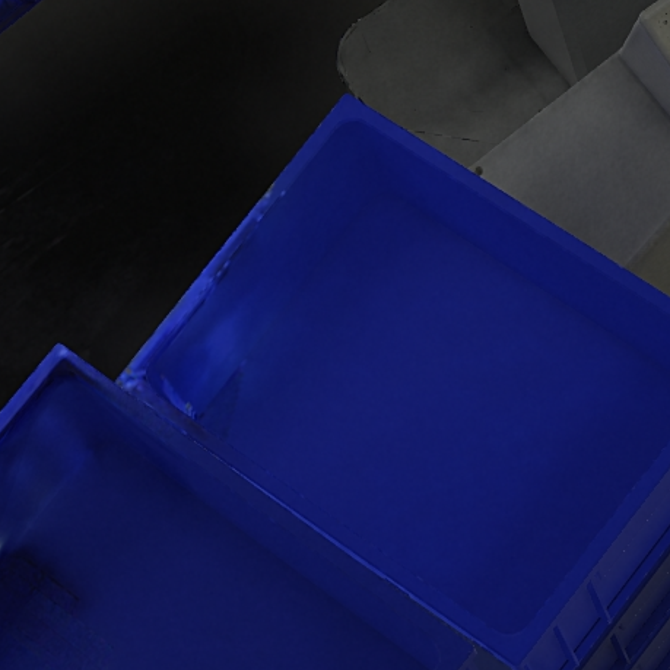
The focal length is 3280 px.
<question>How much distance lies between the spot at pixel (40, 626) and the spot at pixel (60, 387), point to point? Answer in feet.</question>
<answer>0.7 feet</answer>
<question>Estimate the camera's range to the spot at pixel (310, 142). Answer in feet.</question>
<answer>10.0 feet</answer>
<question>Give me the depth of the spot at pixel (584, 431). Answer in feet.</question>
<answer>10.0 feet</answer>
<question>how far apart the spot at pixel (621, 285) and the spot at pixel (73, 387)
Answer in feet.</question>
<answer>1.6 feet</answer>
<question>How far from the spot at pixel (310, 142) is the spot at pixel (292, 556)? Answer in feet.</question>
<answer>1.4 feet</answer>
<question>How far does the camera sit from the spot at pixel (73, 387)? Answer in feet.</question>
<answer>9.4 feet</answer>
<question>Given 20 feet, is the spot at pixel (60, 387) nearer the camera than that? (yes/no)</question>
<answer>Yes</answer>
